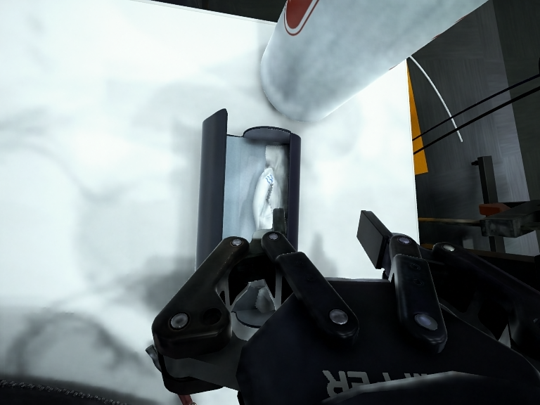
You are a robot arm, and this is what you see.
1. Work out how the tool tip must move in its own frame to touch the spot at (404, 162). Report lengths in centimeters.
Right: 12.2 cm, up: 1.1 cm and forward: 13.3 cm
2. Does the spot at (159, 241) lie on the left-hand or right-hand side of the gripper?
Left
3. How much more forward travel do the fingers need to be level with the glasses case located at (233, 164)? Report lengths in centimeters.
6.3 cm
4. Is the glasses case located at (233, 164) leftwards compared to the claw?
Yes
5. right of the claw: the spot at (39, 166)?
No
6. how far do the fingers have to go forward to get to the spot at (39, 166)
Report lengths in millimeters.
19 mm
